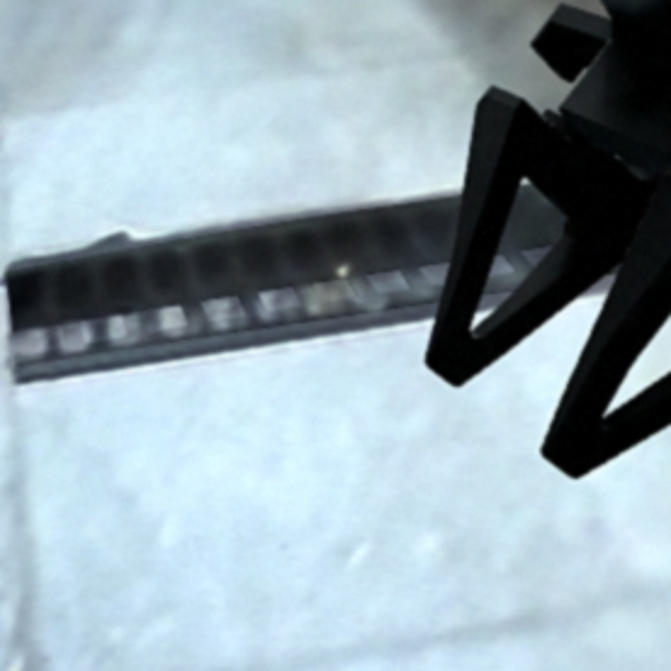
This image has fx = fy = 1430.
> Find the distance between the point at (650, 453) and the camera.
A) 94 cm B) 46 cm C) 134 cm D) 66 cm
C
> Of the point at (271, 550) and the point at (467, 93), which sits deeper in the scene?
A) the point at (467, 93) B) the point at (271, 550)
A
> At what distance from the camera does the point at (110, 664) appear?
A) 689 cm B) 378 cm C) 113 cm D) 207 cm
C
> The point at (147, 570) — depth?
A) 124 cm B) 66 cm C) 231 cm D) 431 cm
A
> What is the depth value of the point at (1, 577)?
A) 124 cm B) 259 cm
A
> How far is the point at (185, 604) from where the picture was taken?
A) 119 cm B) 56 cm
A
